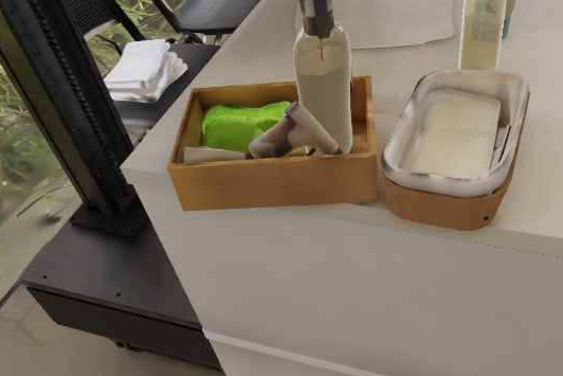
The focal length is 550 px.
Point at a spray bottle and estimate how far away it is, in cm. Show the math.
Position in the image: (330, 94)
Opposite edges: (297, 91), (352, 86)
Apparent size = sqrt((352 - 297)**2 + (91 - 86)**2) = 55 px
Real size ~ 6.2 cm
Distance = focal length * real size / apparent size = 550 * 6.2 / 55 = 62.0 cm
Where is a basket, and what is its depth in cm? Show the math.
Position in the image: (446, 191)
Opposite edges: (391, 131), (516, 158)
Apparent size = sqrt((516 - 391)**2 + (158 - 131)**2) = 128 px
Real size ~ 13.3 cm
Distance = focal length * real size / apparent size = 550 * 13.3 / 128 = 57.1 cm
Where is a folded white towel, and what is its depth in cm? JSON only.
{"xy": [156, 66], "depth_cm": 161.6}
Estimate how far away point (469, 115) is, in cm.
66.2
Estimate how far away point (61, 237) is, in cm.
130.7
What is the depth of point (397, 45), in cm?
84.5
